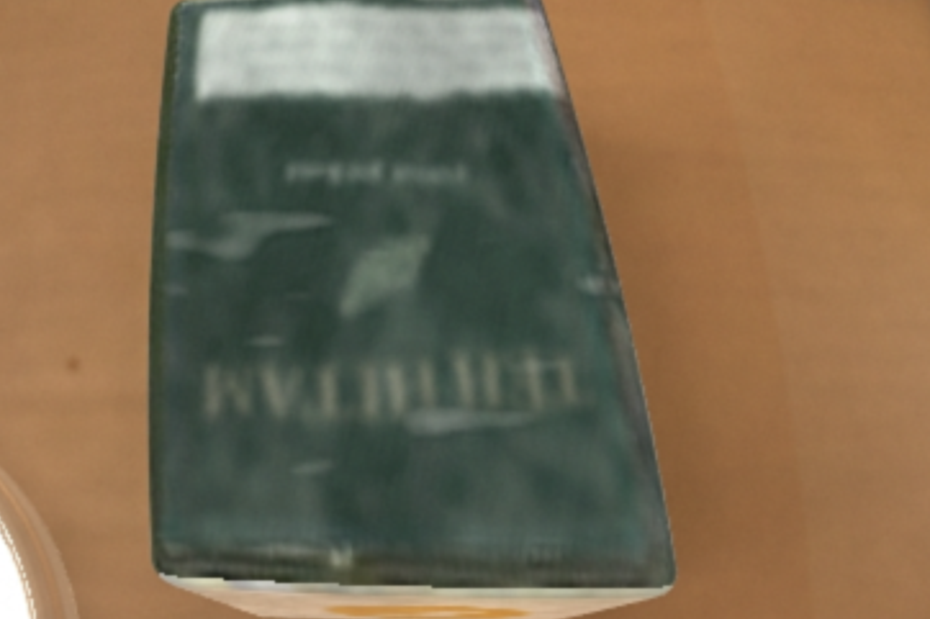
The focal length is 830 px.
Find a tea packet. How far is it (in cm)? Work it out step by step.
Position in the image: (324, 363)
Opposite edges: (149, 309), (623, 298)
Span in the image = √((623 − 149)² + (309 − 298)²) = 474 px
True span ≈ 5.0 cm
Depth = focal length × true span / span in the image = 830 × 5.0 / 474 = 8.8 cm
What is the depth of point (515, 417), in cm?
8.2
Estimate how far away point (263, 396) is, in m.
0.081
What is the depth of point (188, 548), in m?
0.077
